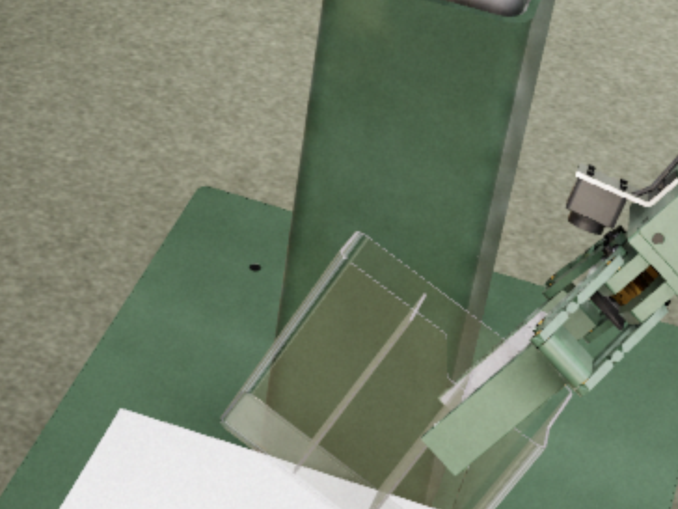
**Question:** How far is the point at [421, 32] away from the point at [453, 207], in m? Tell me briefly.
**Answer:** Around 0.14 metres, point to point.

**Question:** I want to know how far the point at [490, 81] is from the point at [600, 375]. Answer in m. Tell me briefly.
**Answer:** Approximately 0.52 metres.

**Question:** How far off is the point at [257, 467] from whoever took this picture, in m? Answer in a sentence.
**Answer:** I'd estimate 1.30 metres.

